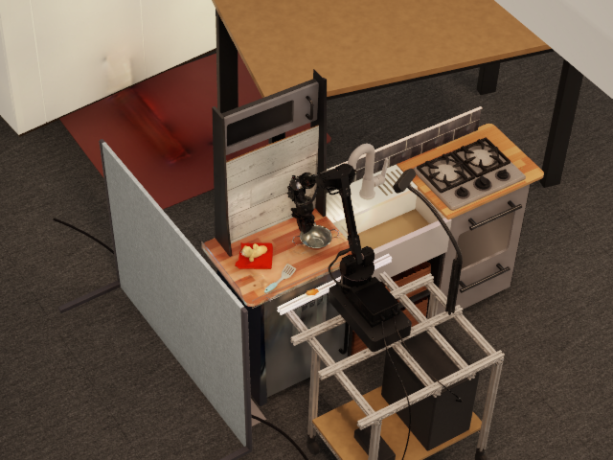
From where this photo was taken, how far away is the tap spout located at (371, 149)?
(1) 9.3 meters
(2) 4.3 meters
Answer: (2) 4.3 meters
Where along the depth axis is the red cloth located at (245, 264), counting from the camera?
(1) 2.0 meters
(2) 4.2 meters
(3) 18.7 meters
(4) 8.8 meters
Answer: (2) 4.2 meters
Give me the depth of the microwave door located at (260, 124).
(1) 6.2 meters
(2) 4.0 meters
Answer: (2) 4.0 meters
